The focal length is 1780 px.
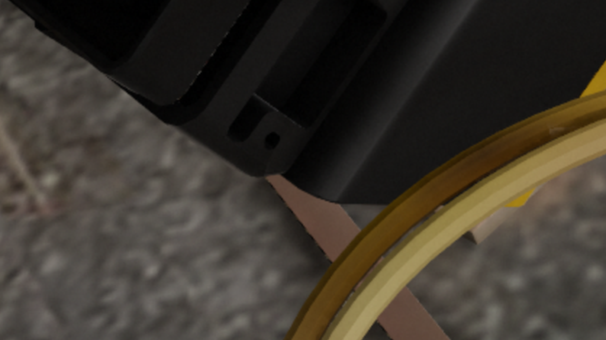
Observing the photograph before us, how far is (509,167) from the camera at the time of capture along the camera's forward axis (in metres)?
0.196

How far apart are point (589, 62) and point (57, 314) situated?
131 millimetres

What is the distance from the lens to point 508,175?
0.640 feet

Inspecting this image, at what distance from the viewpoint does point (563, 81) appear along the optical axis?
247mm

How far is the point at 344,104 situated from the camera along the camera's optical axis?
230mm

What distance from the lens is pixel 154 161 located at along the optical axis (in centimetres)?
35.5

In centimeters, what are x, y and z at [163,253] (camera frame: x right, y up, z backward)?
(-2.7, -1.6, -33.9)

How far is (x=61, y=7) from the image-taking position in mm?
218

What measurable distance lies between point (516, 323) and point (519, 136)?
108 millimetres

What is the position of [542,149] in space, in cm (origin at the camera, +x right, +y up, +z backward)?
(2.6, 0.2, -19.7)

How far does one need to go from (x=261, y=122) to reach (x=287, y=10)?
0.015m

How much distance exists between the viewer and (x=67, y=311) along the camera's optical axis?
1.106ft

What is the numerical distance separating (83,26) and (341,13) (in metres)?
0.036

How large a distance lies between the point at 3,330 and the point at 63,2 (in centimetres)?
13.4

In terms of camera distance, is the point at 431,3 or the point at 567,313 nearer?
the point at 431,3

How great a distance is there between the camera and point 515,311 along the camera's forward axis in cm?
30.3

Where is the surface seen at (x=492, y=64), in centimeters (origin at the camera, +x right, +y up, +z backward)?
(2.5, 1.4, -23.5)

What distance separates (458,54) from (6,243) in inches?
5.94

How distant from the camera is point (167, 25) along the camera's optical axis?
20.2 centimetres
